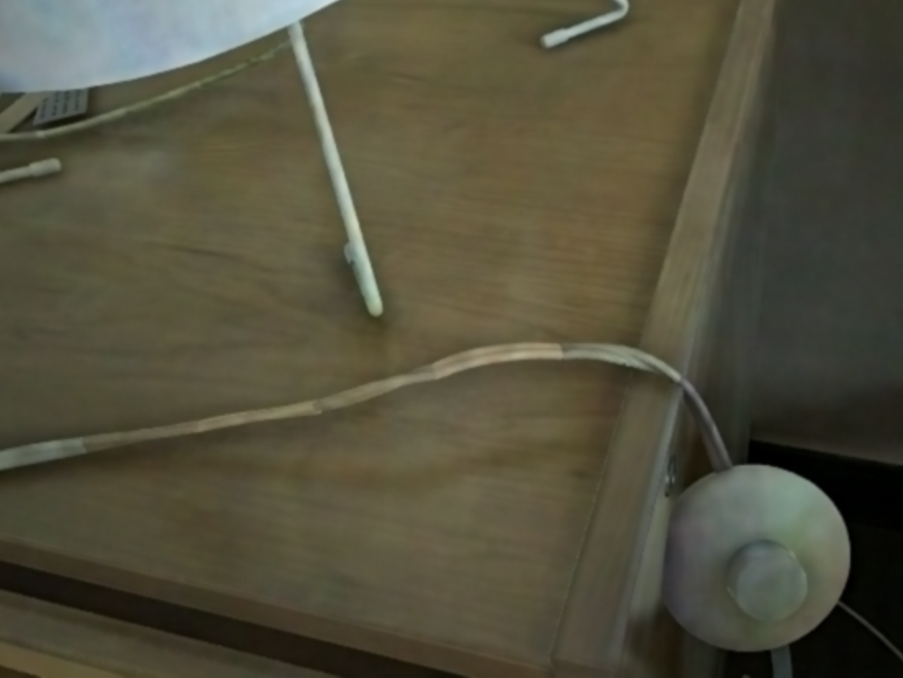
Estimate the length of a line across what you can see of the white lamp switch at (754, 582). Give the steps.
Physical span ≈ 6.8 cm
Edge pixels: (747, 651), (767, 465)
Apparent span = √((767 − 747)² + (651 − 465)²) = 187 px
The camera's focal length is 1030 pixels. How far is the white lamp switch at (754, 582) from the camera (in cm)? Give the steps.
Depth = focal length × physical span ÷ apparent span = 1030 × 6.8 ÷ 187 = 37.5 cm
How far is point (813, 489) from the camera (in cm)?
36.3
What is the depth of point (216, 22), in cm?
35.8
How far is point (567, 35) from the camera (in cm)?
56.1
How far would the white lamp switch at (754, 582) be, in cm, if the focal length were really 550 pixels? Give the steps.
Depth = focal length × physical span ÷ apparent span = 550 × 6.8 ÷ 187 = 20.0 cm
